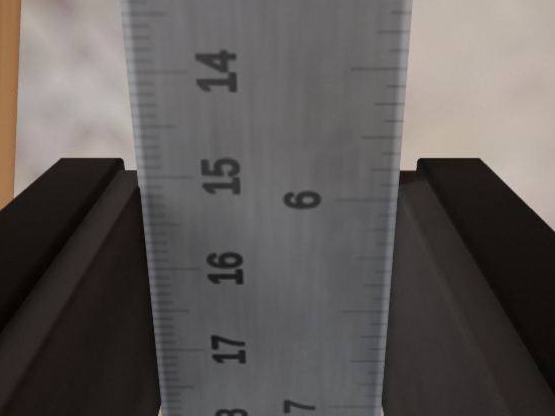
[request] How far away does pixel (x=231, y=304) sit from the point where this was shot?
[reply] 6.3 cm
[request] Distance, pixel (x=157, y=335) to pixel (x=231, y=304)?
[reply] 0.9 cm
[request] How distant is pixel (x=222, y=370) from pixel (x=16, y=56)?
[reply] 11.6 cm
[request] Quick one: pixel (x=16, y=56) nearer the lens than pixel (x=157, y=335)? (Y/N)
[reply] N
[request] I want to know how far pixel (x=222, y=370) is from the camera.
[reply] 6.7 cm
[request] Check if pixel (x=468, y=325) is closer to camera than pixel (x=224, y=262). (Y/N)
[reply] Y
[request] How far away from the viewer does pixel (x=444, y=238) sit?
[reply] 4.7 cm
